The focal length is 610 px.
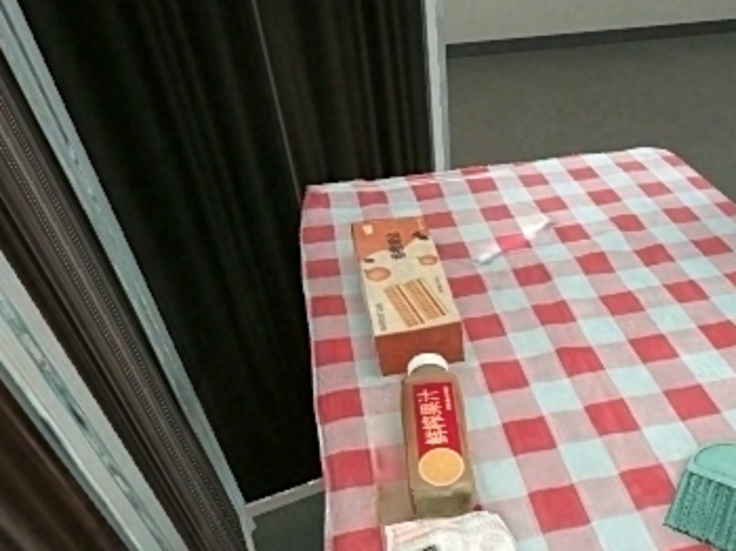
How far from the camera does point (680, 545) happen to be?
40.4cm

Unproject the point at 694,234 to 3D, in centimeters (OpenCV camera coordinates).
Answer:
(43.5, -5.8, 75.6)

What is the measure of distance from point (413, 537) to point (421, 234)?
37.7 cm

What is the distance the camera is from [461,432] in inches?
19.16

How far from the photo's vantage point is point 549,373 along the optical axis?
58.3 cm

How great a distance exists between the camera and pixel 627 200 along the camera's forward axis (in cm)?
84.2

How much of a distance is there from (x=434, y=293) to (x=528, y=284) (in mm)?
145

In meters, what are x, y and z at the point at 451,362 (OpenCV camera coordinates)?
(0.089, 0.089, 0.614)

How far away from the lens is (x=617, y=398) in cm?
53.9

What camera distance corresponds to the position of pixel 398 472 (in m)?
0.512

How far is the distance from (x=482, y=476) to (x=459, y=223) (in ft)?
1.398

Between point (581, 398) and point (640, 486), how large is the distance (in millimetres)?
112

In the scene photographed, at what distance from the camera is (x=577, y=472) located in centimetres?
47.8

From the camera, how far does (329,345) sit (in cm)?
66.1
